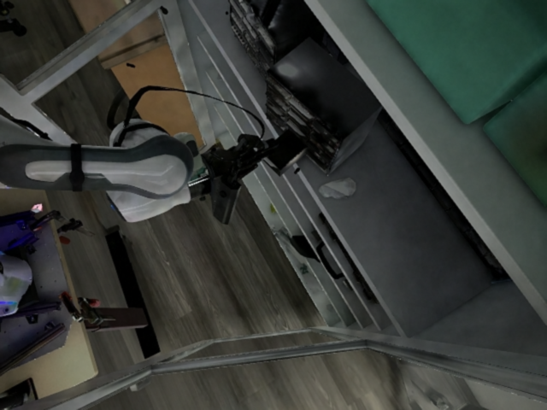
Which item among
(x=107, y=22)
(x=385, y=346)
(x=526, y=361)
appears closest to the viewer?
(x=526, y=361)

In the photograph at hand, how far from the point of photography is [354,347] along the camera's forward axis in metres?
0.78

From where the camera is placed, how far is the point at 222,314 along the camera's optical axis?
189.8 centimetres

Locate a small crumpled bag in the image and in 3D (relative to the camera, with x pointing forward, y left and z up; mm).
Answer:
(345, 186), at (893, -177, 45)

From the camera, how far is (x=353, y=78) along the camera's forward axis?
76.4 centimetres

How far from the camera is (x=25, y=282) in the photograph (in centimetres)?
100.5

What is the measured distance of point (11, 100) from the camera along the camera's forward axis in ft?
3.11

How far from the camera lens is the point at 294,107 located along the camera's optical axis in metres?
0.76

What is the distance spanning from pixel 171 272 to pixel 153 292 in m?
0.13

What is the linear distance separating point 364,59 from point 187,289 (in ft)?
5.56

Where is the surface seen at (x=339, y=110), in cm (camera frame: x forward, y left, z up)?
(74.1, -13.4, 19.2)

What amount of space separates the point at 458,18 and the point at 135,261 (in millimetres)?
1914

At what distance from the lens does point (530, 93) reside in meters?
0.36

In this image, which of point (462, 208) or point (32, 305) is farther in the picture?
point (32, 305)

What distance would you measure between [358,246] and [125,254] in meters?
1.46

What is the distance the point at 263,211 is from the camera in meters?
1.93

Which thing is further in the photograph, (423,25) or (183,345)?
(183,345)

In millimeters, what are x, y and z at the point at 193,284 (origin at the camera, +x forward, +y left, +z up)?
(1941, 425, -420)
